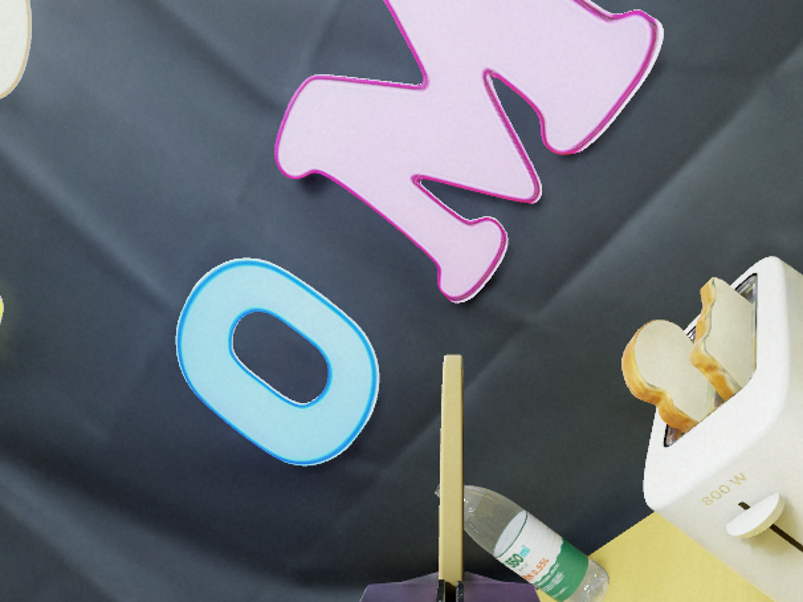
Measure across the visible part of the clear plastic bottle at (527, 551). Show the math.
True span ≈ 6.1 cm
Endpoints: (514, 569), (546, 526)
Span in pixels = sqrt((546 - 514)^2 + (569 - 526)^2) = 54 px
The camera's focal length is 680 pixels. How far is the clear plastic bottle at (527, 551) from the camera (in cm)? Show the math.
Depth = focal length * true span / span in pixels = 680 * 6.1 / 54 = 76.8 cm
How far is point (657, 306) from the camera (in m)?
0.773
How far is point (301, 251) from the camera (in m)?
0.860
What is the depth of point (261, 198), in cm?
84.2
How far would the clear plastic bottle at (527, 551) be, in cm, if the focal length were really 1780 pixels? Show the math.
Depth = focal length * true span / span in pixels = 1780 * 6.1 / 54 = 201.1 cm
